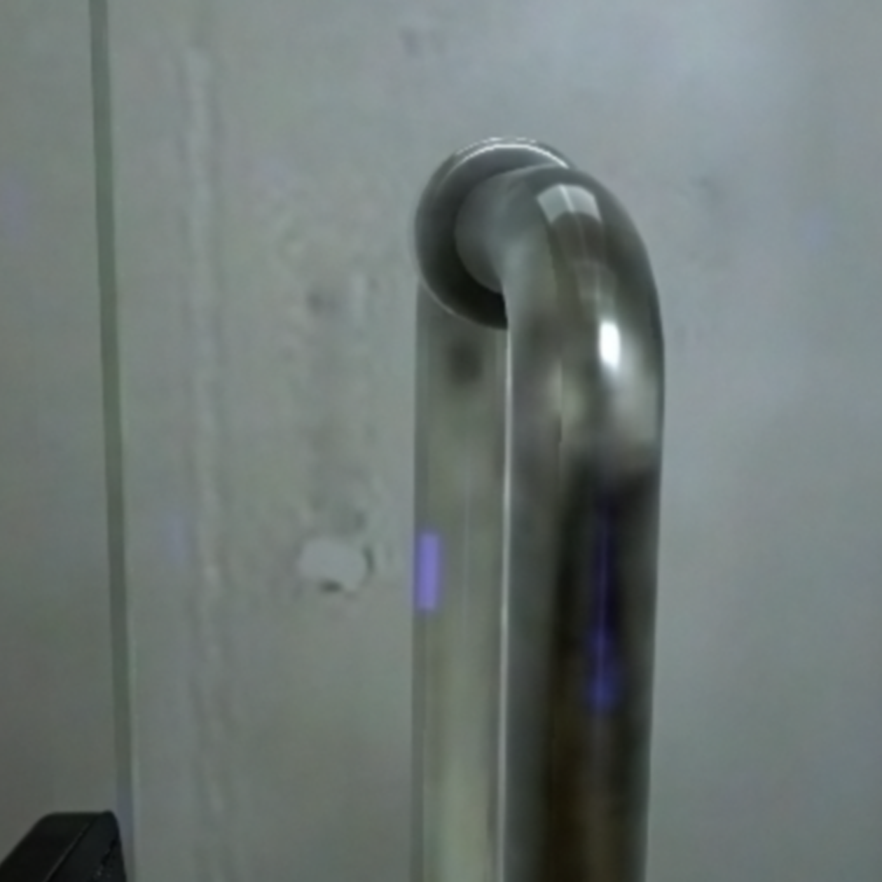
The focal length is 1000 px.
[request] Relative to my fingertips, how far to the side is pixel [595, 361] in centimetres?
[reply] right 0.5 centimeters
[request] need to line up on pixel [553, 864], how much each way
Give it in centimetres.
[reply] right 0.0 centimeters; down 1.5 centimeters
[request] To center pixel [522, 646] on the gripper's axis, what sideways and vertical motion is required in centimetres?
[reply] left 0.4 centimeters; up 1.4 centimeters
